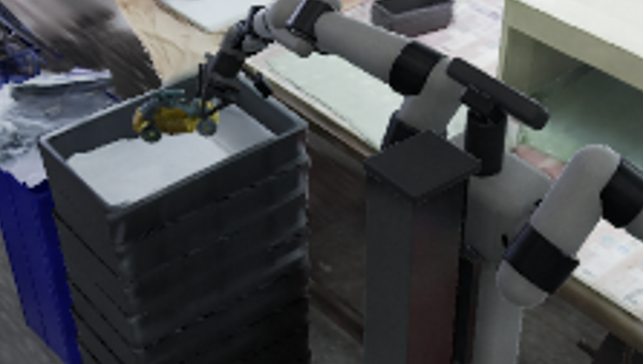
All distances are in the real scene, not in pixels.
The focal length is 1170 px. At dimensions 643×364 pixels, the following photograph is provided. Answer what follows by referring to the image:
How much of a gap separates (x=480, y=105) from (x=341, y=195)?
192.0 centimetres

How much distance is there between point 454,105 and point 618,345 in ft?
3.18

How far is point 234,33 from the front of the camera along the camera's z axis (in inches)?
87.38

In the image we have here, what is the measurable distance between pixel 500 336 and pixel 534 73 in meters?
0.96

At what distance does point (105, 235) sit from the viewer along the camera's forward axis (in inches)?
88.26

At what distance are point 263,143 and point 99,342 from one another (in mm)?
598

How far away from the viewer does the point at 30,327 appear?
3.10 meters

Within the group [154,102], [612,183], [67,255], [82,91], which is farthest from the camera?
[82,91]

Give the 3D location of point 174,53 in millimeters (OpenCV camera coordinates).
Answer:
(-335, -294, 2691)

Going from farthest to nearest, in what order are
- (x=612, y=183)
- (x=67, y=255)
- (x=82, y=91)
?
(x=82, y=91)
(x=67, y=255)
(x=612, y=183)

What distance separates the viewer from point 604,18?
7.740ft

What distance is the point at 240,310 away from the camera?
2528mm

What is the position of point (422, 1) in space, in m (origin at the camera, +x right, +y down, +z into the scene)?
(0.257, -0.459, 2.959)

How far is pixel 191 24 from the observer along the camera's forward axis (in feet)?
9.40

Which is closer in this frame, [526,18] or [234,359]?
[526,18]

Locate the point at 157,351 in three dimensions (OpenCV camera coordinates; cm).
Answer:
(-33.6, 34.5, 241.9)

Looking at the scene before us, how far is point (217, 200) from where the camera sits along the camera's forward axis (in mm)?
2328

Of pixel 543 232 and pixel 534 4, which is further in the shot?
pixel 534 4

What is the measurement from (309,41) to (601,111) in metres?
0.94

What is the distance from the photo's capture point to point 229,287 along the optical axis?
2.47m

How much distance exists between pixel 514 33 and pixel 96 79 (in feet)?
3.60

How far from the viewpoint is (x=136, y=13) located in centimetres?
282.6

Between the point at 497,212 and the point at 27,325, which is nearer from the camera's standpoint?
the point at 497,212
